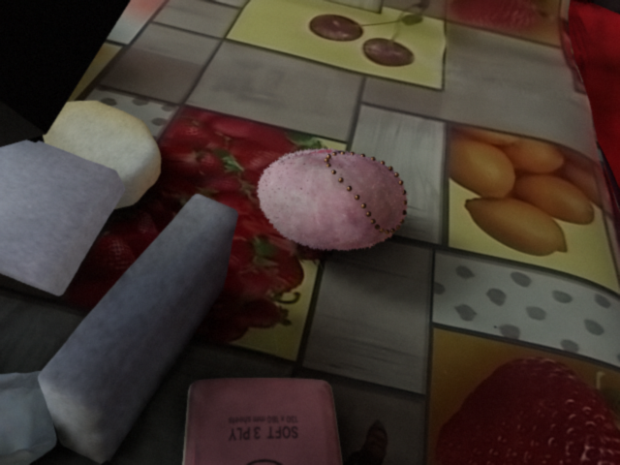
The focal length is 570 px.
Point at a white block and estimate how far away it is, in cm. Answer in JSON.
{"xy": [127, 367], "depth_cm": 17.5}
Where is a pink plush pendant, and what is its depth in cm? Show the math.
Location: (318, 185)
Opposite edges: (259, 199), (406, 199)
Size in the image = 406 - 259 = 147 px
True size ~ 6.8 cm
Distance from the camera = focal length * true size / size in the image = 570 * 6.8 / 147 = 26.4 cm
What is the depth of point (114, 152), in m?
0.28
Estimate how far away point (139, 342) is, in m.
0.18
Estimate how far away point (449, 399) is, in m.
0.23
